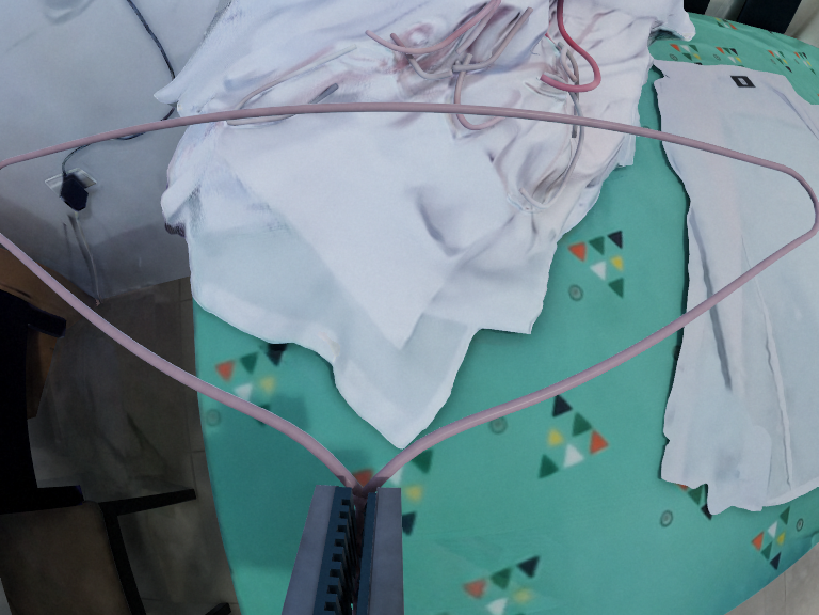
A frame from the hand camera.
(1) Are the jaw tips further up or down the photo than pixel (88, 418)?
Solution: down
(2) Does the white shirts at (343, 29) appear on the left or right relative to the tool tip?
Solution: left
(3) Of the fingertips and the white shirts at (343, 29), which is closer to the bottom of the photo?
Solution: the fingertips
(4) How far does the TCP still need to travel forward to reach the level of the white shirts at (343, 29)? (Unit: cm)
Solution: roughly 25.4cm
